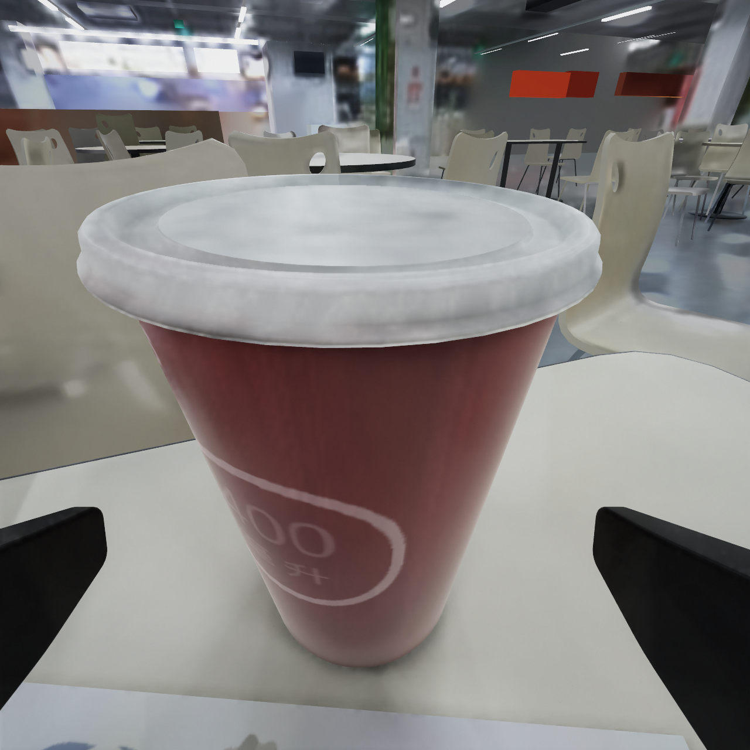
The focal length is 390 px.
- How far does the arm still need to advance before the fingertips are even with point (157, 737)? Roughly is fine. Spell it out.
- two centimetres
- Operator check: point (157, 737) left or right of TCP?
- left
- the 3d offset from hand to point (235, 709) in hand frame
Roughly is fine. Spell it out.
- three centimetres to the left, seven centimetres down and three centimetres forward
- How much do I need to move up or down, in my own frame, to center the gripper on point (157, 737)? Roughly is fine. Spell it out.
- seven centimetres down
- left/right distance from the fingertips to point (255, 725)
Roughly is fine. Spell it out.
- three centimetres to the left
